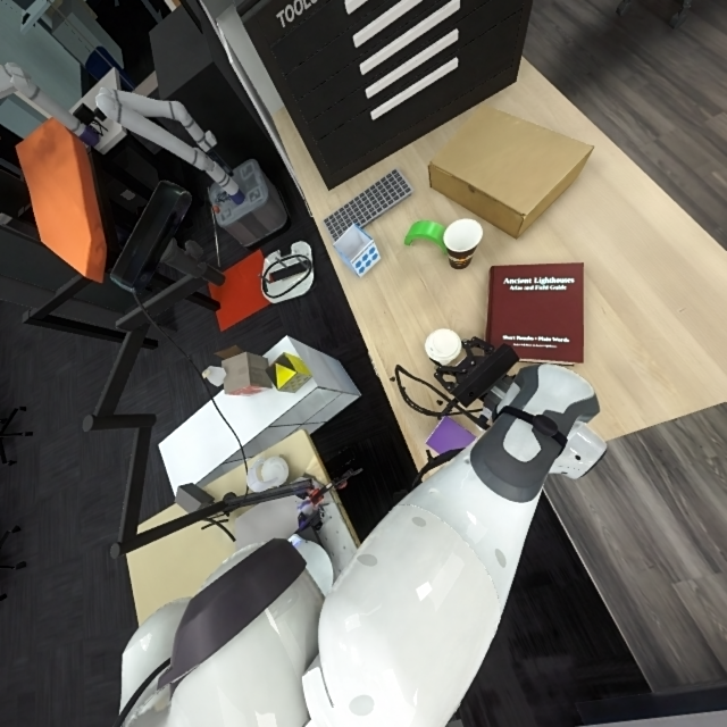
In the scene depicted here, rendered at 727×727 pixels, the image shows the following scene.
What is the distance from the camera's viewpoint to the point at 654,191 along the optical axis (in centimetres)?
60.4

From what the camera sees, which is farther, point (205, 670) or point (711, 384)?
point (711, 384)

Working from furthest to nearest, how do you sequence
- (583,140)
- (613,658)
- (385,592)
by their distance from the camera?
(613,658) → (583,140) → (385,592)

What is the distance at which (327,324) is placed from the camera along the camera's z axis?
5.990 feet

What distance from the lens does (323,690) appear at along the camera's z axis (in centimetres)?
15.8

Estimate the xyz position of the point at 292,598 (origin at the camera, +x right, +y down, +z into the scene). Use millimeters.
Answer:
(-56, 185, 197)

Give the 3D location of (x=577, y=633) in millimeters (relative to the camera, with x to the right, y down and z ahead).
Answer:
(970, 1222, 1133)

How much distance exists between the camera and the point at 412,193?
80.5 centimetres

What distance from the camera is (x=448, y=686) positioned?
0.469 ft

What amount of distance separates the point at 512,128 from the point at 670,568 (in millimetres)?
1819

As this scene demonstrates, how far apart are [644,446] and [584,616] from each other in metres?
0.821

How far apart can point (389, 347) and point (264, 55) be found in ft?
2.439

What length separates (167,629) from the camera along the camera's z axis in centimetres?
35.0

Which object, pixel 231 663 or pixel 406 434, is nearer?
pixel 231 663

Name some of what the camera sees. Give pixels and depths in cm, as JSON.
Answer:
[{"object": "brown cardboard box", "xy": [501, 163], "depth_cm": 64.4}, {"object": "green arch", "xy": [422, 231], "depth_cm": 69.3}, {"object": "small keyboard", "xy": [379, 203], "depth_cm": 81.2}, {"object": "paper cup", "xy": [466, 245], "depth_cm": 70.0}, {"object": "carton", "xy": [247, 367], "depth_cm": 103.8}]

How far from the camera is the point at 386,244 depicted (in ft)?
2.625

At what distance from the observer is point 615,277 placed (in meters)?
0.596

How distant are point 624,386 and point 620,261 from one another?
0.986ft
